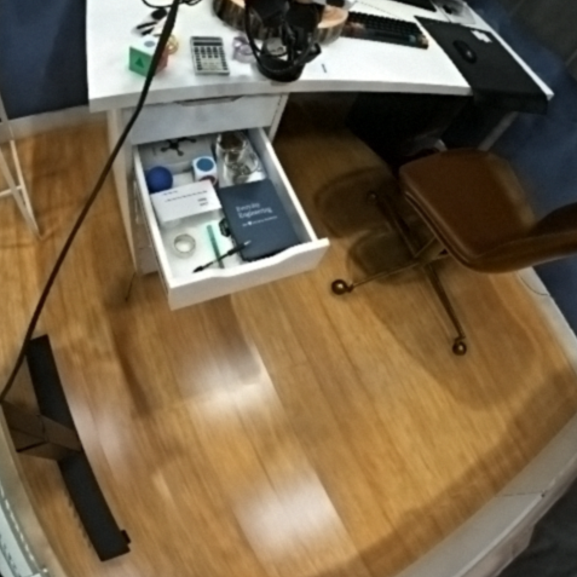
Depth estimate for the point at (532, 182), please. Use a full sentence.
The camera is separated from the point at (532, 182) by 151.9 cm.
Determine whether the grey calculator near (213, 56) is positioned farther from the camera than the brown chair near (486, 201). Return a boolean.
false
From the point at (542, 351), how far is the brown chair near (486, 201)? Use a full sentence.
The distance from the point at (542, 351) to the brown chair near (486, 201) is 84.6 cm.
Which of these is closer to the viewer: the point at (194, 576) or the point at (542, 351)? Use a full sentence.
Between the point at (194, 576) and the point at (542, 351), the lens is nearest to the point at (194, 576).
